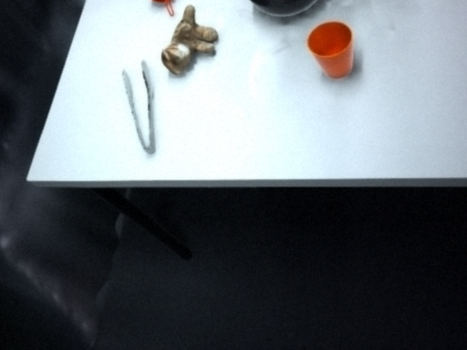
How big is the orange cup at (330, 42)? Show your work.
True size ≈ 10.1 cm
Edges: (330, 21), (330, 77)
Size in the image = 77 - 21 = 56 px
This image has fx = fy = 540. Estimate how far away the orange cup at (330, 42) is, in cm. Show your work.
Depth = focal length * true size / size in the image = 540 * 10.1 / 56 = 97.4 cm
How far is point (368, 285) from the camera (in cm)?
148.3
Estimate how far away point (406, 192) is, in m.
1.57
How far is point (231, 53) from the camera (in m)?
1.12
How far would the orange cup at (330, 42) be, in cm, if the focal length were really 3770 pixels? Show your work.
Depth = focal length * true size / size in the image = 3770 * 10.1 / 56 = 679.9 cm
